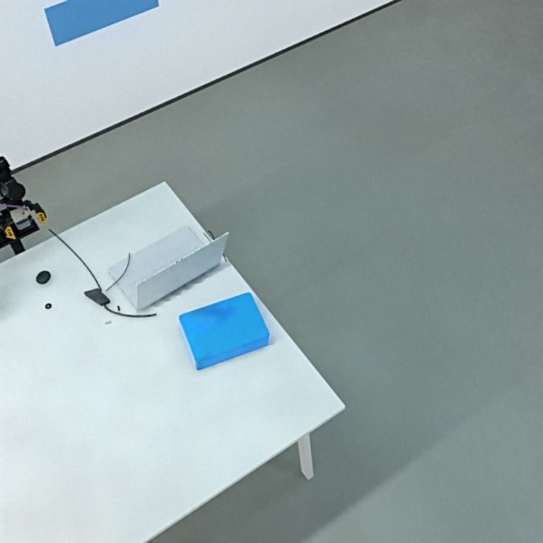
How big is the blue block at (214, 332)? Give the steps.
True size ≈ 28.5 cm
Opposite edges: (186, 343), (262, 316)
Size in the image = sqrt((262 - 186)^2 + (343 - 316)^2) = 81 px
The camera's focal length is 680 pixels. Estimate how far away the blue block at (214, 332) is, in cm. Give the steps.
Distance from the camera = focal length * true size / size in the image = 680 * 28.5 / 81 = 239.3 cm
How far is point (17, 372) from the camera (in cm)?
235.7
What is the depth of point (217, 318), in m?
2.400
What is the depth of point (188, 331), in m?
2.368
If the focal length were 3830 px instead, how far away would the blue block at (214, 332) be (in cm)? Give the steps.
Distance from the camera = focal length * true size / size in the image = 3830 * 28.5 / 81 = 1347.6 cm
